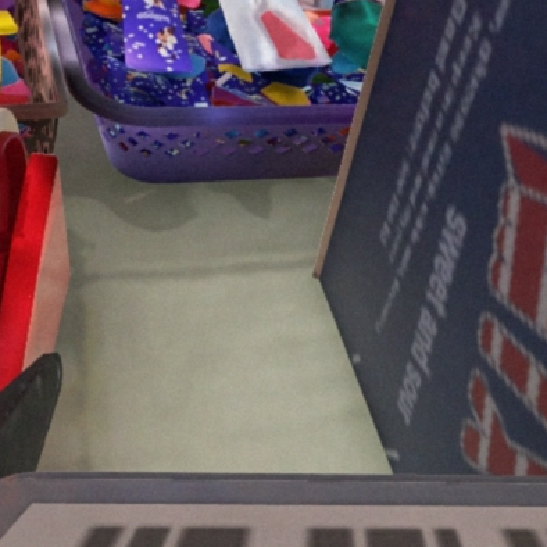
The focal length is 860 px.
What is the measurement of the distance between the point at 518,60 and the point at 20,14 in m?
0.344

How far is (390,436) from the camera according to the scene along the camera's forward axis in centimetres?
34.3

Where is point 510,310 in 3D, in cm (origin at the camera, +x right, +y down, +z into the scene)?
(6.9, 1.1, 24.7)

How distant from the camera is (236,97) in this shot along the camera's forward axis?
1.420 ft

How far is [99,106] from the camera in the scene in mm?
374

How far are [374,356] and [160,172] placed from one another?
0.149m

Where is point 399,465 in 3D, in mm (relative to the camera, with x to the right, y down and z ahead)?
(50, 76, 338)

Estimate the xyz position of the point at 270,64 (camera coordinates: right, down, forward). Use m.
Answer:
(-0.002, -0.099, 0.407)

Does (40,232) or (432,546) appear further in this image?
(40,232)

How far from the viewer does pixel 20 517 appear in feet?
0.115

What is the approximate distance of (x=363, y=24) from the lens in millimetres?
439

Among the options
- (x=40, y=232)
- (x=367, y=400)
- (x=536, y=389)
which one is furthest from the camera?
(x=367, y=400)

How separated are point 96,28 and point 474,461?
313mm

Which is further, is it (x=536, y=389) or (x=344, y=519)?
(x=536, y=389)

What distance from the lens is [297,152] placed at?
431mm

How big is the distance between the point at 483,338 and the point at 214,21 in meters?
0.245

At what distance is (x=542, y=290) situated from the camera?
0.230m

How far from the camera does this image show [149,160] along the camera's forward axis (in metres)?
0.416

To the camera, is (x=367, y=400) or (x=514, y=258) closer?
(x=514, y=258)

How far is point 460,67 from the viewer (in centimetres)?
26.0

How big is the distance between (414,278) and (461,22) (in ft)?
0.306

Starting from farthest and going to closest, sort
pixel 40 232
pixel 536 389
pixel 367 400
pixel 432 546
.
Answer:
pixel 367 400 > pixel 40 232 > pixel 536 389 > pixel 432 546
